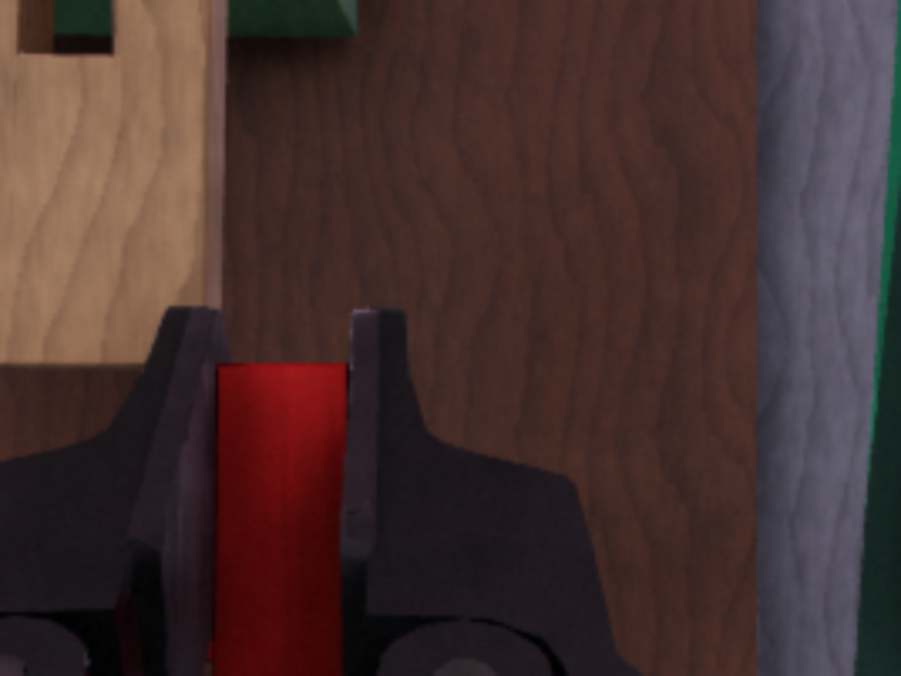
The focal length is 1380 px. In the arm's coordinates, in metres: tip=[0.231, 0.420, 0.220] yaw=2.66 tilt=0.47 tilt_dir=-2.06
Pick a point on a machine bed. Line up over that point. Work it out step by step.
Machine bed: pixel (132, 166)
Going straight down, the gripper lands at: (340, 352)
Offset right in the image: about -0.021 m
Offset up in the image: about 0.024 m
Image right, in the arm's axes = (cos(yaw), sin(yaw)) = (cos(2.66), sin(2.66)) = (-0.886, 0.463)
Image up, in the arm's axes = (-sin(yaw), cos(yaw)) = (-0.463, -0.886)
Move = offset right * image right + offset up * image up = -0.021 * (-0.886, 0.463) + 0.024 * (-0.463, -0.886) = (0.007, -0.031) m
Goal = tip + move = (0.231, 0.420) + (0.007, -0.031) = (0.238, 0.389) m
Length of the move = sqrt(0.007^2 + (-0.031)^2) = 0.032 m
Lined up before moving (within 0.02 m)? 0.032 >= 0.02, so no
